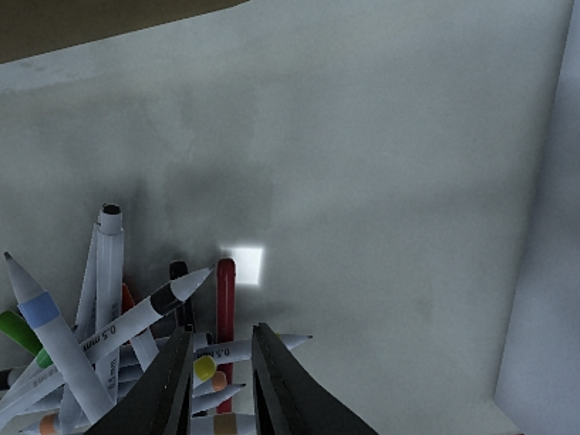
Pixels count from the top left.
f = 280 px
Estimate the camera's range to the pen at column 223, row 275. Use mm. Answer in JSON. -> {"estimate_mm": 127}
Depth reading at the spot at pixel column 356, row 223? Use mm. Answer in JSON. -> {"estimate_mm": 146}
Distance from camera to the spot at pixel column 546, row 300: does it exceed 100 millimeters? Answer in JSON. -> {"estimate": true}
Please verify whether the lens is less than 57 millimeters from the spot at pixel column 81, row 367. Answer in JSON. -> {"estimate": false}
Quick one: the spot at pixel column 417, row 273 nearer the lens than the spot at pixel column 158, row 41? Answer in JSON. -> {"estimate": false}
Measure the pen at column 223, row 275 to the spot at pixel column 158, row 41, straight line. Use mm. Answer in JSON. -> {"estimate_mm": 98}
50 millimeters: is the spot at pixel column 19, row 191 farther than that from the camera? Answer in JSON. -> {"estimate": true}
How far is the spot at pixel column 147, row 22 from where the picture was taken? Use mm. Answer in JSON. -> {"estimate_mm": 66}
